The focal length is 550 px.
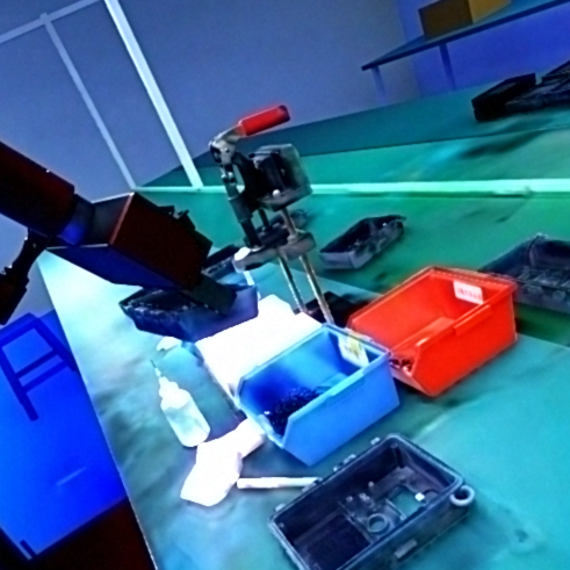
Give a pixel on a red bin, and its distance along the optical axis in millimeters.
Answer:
[456,309], 655 millimeters

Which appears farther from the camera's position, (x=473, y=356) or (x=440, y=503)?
(x=473, y=356)

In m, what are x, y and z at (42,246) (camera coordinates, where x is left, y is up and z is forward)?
(0.523, 0.079, 1.167)

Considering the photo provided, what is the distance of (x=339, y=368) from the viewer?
0.65 metres

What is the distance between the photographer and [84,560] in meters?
1.11

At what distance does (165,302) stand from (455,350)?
0.33 meters

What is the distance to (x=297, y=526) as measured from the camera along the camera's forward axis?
441 mm

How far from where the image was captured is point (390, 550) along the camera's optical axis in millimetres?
375

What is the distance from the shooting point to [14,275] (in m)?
1.19

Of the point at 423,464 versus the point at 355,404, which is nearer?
the point at 423,464

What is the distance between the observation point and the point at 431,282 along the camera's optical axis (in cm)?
66.8

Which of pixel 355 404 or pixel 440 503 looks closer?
pixel 440 503

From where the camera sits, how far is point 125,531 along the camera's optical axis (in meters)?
1.15

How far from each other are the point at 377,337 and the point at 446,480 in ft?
0.81

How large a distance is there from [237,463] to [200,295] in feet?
0.60

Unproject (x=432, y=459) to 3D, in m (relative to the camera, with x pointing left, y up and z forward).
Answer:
(-0.117, -0.140, 0.430)

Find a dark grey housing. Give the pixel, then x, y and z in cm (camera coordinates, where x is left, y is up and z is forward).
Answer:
(320, 512), at (-3.1, -19.5, 45.0)

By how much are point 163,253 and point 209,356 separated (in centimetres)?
34.4

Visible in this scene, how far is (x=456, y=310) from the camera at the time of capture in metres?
0.66
